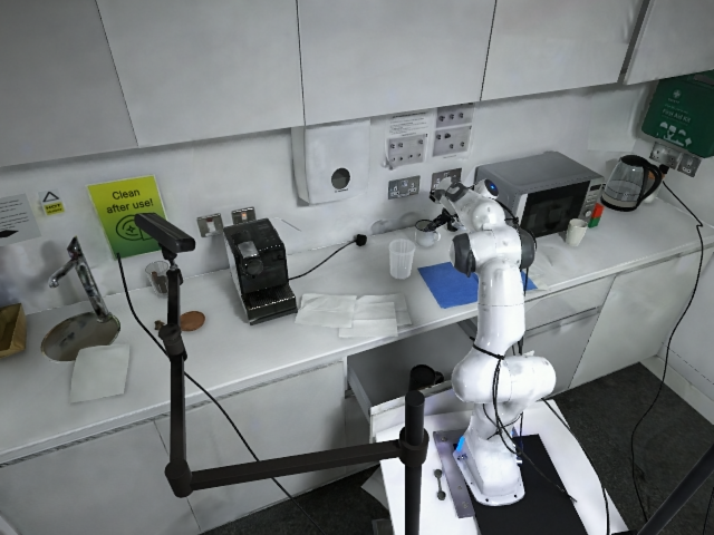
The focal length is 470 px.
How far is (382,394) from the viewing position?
1622 mm

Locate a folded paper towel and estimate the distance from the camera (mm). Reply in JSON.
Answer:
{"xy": [379, 322], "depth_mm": 1613}

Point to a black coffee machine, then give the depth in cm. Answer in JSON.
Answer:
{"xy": [253, 263], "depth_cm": 151.4}

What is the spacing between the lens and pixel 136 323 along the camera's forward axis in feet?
5.311

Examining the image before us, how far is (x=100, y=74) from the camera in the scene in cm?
109.9

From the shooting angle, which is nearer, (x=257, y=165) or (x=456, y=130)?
(x=257, y=165)

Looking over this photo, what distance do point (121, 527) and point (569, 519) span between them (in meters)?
1.431

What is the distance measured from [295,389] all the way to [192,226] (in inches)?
27.41

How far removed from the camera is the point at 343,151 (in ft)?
5.316

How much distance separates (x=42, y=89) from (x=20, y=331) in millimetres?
863

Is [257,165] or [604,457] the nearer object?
[257,165]

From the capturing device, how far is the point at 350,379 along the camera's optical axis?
1630 mm

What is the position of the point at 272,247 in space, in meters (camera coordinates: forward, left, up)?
(1.567, 0.281, 0.065)

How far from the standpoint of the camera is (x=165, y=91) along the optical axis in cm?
117.0

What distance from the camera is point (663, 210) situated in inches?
88.44

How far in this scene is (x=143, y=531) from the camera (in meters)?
1.666

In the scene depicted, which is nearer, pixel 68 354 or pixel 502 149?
pixel 68 354

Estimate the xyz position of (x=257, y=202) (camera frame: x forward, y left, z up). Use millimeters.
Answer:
(1755, 373, 244)

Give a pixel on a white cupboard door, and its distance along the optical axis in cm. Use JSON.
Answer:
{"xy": [649, 302], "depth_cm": 218.0}

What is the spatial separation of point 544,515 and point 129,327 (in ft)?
4.580
